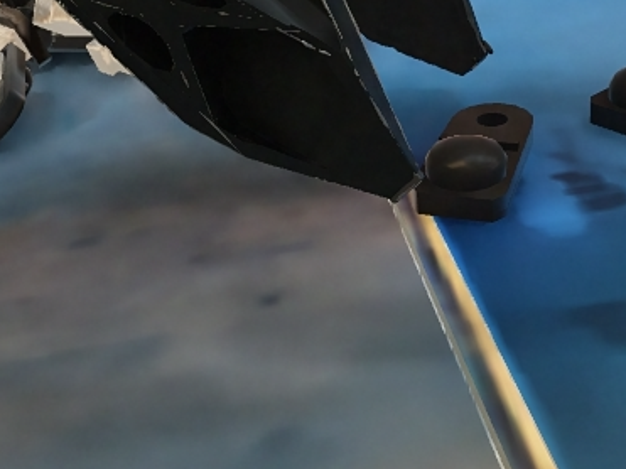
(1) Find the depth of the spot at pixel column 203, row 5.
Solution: About 10.2 centimetres
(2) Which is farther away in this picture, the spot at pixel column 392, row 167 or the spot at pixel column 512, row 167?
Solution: The spot at pixel column 512, row 167
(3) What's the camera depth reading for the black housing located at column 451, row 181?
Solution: About 16.8 centimetres
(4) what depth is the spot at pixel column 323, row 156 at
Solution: About 11.5 centimetres
